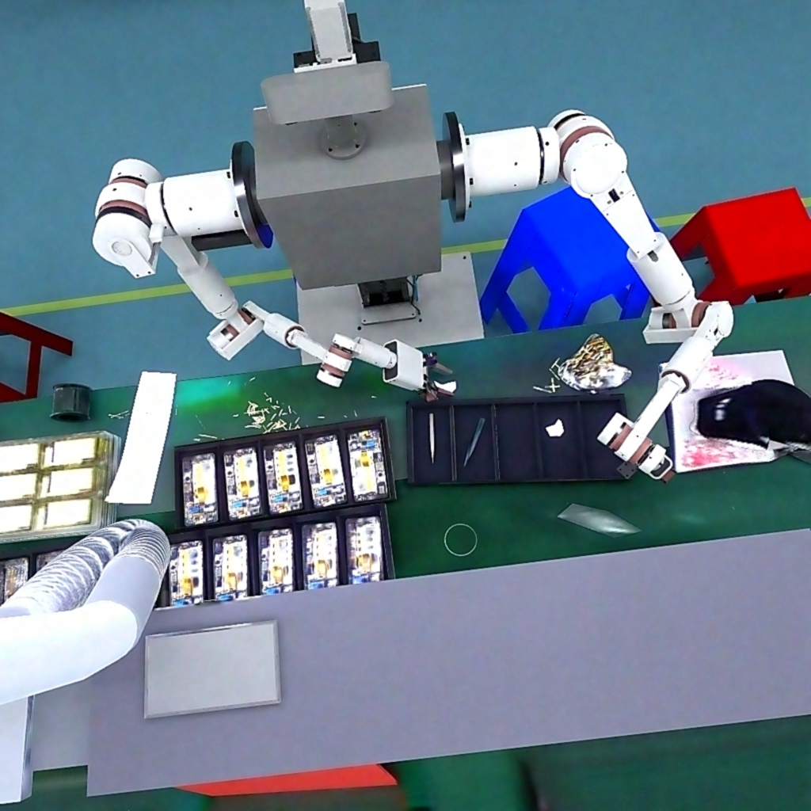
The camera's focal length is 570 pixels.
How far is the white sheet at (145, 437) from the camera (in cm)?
135.6
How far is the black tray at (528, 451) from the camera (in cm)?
128.1
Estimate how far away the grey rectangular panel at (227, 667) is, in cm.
73.9
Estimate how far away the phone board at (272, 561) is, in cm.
123.8
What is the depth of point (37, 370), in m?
2.035
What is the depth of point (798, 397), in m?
1.248
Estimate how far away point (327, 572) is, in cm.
119.1
